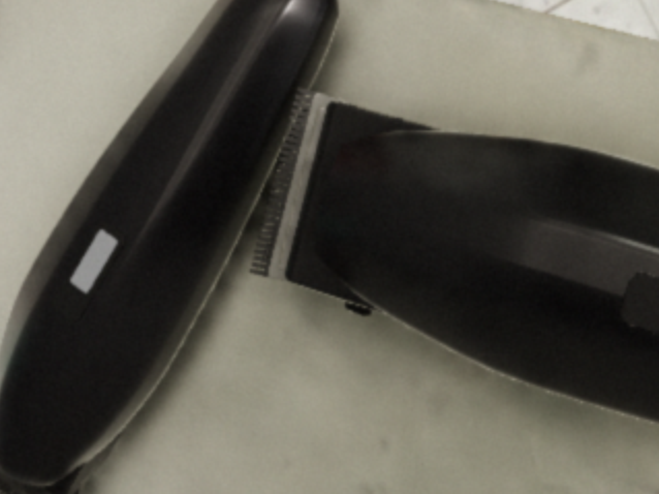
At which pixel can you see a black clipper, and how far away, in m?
(482, 224), 0.143 m

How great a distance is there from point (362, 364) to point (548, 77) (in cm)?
8.5

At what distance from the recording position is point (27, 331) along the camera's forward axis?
0.192m

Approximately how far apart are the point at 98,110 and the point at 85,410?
3.32 inches

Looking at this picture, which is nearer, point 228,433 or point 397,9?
point 397,9

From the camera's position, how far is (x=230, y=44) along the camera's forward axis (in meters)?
0.177

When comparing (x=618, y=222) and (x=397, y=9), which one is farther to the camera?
(x=397, y=9)

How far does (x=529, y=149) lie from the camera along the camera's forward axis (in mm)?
149

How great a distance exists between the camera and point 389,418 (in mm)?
198

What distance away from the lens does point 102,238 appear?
0.184 meters

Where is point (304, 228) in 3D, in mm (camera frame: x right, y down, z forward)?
(-5, -4, 169)

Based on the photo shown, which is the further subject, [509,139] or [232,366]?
[232,366]

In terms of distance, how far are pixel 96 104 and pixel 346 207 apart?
0.100 m

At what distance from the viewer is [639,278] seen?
13.3cm

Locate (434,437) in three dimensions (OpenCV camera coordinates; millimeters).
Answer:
(27, 49, 195)

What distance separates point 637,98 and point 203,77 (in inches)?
3.90

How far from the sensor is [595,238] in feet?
0.447

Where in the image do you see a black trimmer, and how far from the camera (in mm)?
(93, 319), 187 mm

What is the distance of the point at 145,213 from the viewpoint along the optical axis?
182 mm
